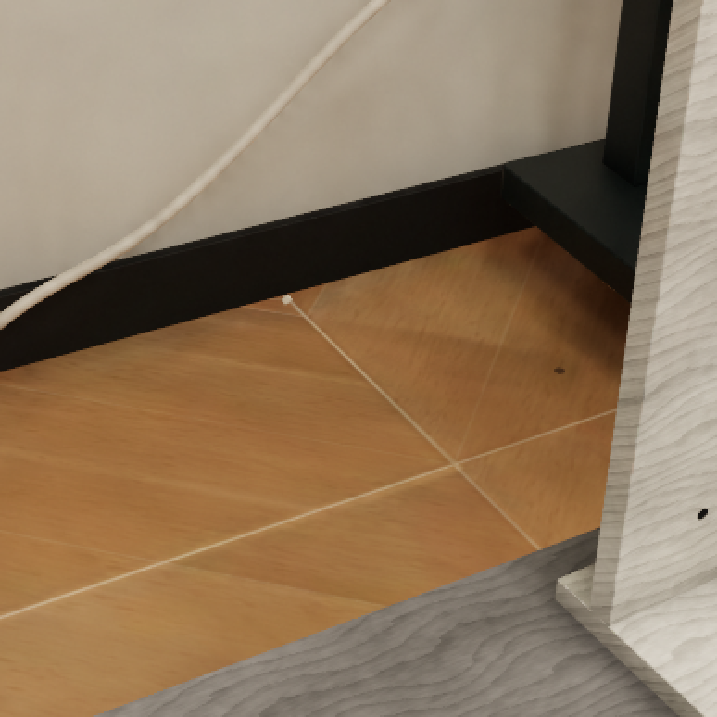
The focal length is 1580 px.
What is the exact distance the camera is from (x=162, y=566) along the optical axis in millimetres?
915

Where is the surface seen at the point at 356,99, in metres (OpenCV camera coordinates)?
(-0.001, -0.181, 1.130)

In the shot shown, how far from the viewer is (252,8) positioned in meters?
1.055

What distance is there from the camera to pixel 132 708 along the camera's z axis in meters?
0.458

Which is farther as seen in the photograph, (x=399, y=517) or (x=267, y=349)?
(x=267, y=349)

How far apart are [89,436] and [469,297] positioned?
0.311 metres

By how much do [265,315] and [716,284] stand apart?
74.2 cm

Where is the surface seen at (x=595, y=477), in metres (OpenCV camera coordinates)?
(0.149, 0.075, 0.992)

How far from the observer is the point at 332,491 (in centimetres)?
97.6

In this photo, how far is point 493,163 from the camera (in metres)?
1.223

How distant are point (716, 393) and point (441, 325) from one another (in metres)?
0.694

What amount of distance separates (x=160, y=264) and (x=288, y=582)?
29.3 cm

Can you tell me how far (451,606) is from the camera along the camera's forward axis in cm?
49.7

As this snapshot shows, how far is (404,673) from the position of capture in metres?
0.472

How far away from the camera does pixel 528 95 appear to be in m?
1.207

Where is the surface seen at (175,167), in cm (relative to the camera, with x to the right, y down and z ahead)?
(-12.3, -12.8, 108.3)

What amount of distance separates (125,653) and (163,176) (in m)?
0.363

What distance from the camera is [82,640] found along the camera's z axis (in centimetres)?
86.2

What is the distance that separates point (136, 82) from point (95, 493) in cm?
26.9
